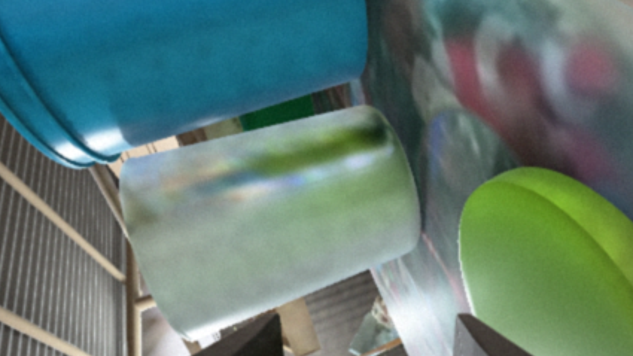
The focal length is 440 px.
- Okay, and how long is the white tub at x=230, y=252?
- The true length of the white tub at x=230, y=252, not its pixel size, is 172 millimetres.
- depth of the white tub at x=230, y=252
- The distance from the camera to the white tub at x=230, y=252 is 263 millimetres.
- Would the white tub at x=230, y=252 go between two walls 66 millimetres apart? (Y/N)
- N.
